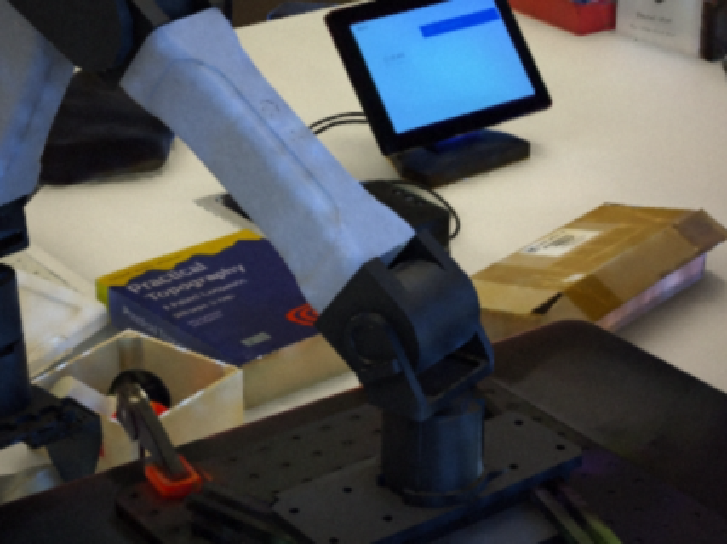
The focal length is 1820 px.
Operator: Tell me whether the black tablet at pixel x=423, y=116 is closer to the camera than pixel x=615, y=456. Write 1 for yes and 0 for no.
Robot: 0
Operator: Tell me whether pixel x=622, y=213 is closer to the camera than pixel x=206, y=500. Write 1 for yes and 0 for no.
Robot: 0
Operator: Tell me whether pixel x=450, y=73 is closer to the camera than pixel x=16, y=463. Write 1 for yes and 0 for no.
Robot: 0
